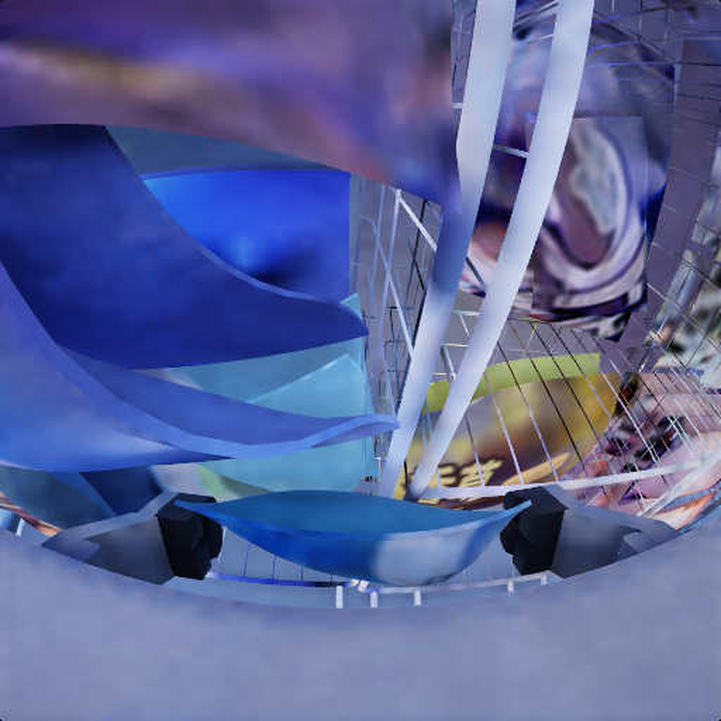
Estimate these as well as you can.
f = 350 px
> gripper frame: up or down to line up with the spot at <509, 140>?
up
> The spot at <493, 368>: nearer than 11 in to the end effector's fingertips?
yes
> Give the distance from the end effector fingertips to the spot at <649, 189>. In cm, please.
22.9
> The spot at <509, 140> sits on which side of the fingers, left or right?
right
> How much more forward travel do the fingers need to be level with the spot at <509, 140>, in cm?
6.5
